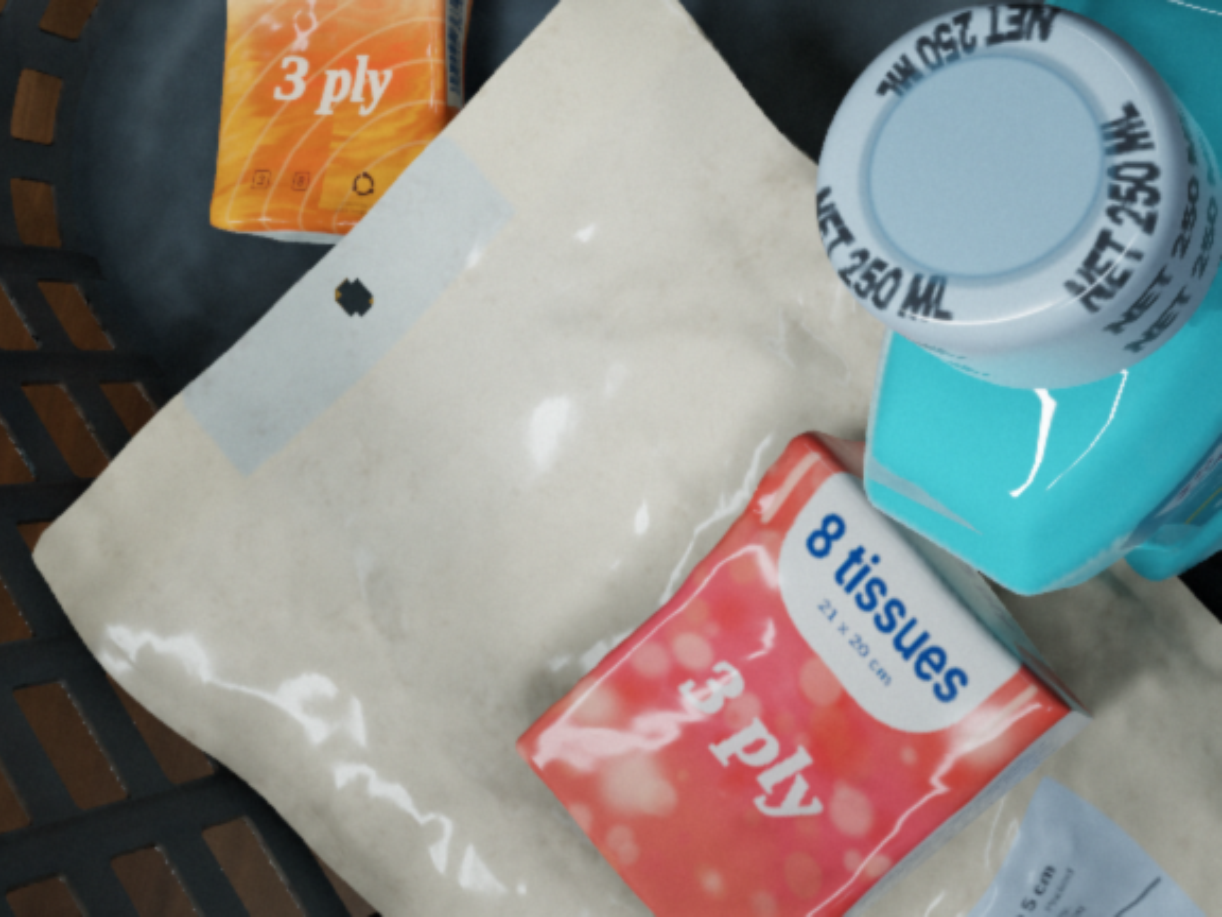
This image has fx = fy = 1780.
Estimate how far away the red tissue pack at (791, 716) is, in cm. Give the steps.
Actual size ≈ 5.4 cm
Opposite edges: (681, 583), (918, 868)
Apparent size = √((918 - 681)² + (868 - 583)²) = 371 px
Depth = focal length · actual size / apparent size = 1780 · 5.4 / 371 = 25.9 cm
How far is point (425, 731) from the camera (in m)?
0.31
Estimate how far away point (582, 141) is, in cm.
31.3
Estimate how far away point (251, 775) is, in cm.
33.2
